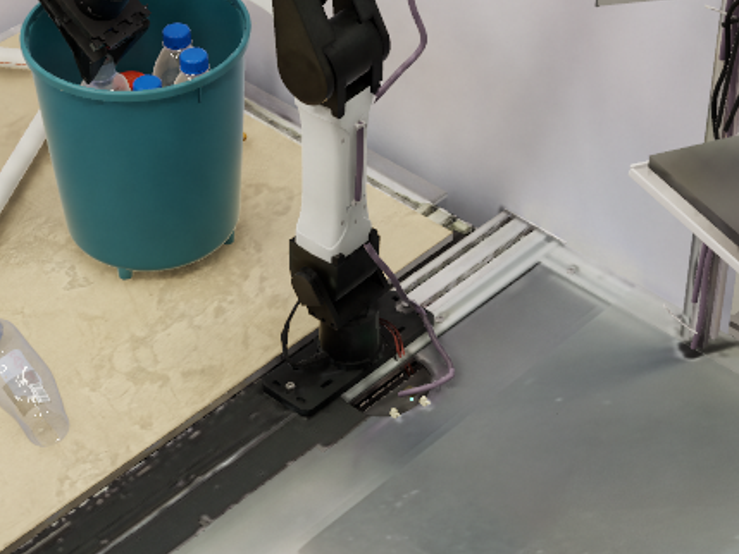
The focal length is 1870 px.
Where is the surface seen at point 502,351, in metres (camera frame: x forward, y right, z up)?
(1.980, 0.139, -0.078)

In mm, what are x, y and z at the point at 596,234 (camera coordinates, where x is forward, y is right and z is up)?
(2078, 252, 47)

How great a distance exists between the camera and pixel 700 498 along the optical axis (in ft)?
5.978

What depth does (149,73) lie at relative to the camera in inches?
84.11

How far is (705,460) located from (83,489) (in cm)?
61.1

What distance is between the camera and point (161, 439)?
1.897 m

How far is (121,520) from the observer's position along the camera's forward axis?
1.807 metres

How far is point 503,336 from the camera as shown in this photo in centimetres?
199.8

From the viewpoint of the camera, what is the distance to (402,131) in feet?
7.324

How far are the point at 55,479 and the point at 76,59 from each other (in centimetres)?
46.4

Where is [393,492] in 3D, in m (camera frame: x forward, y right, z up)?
(1.829, 0.023, -0.209)

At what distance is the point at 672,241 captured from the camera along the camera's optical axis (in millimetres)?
1998

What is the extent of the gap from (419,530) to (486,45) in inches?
22.17

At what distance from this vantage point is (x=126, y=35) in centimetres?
195.8

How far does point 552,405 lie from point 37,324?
22.14 inches

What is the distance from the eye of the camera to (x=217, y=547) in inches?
69.98

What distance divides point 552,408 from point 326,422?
0.753 ft
